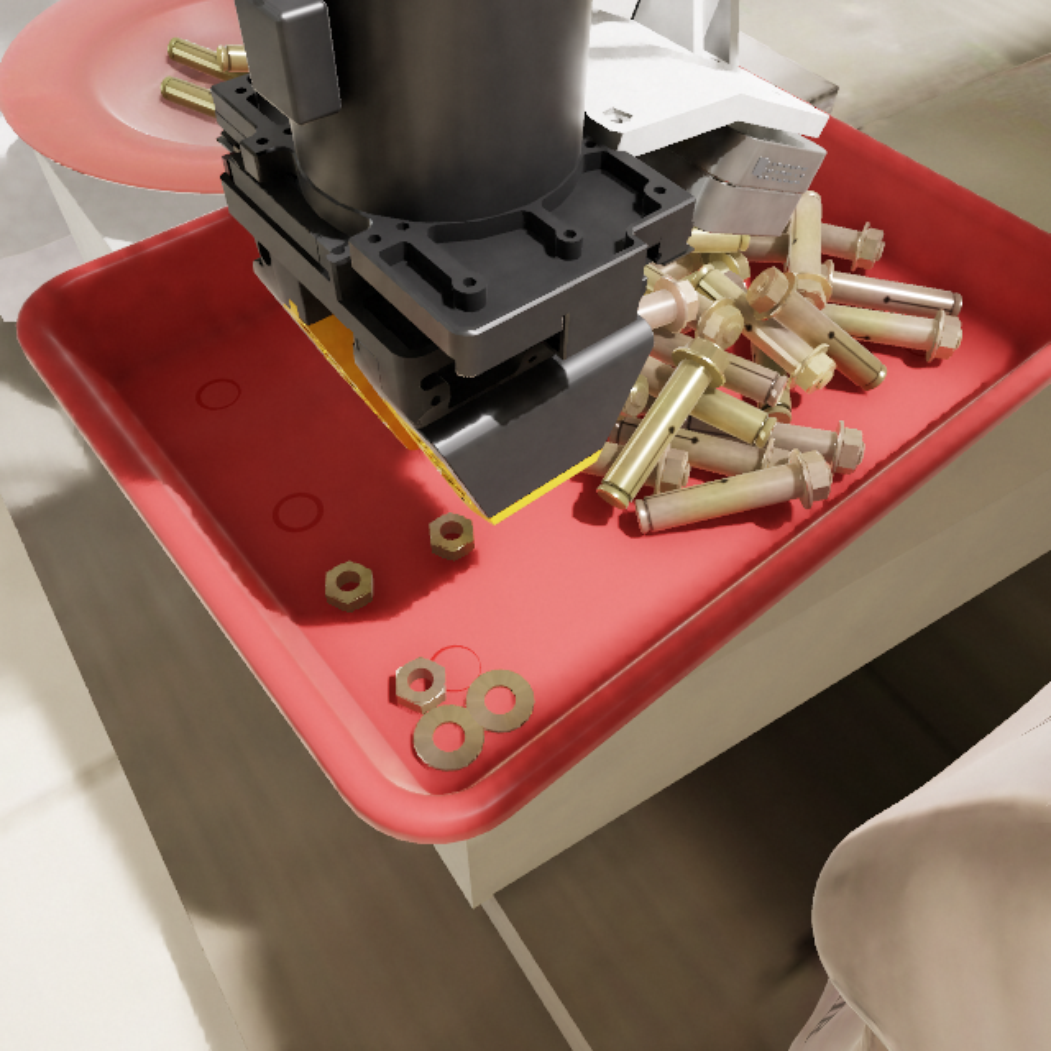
I need the width of the metal washer @ (481, 683). A rough figure will do.
=> 2 cm
For this image, determine the depth of the metal nut @ (463, 549). A rough figure will do.
=> 28 cm
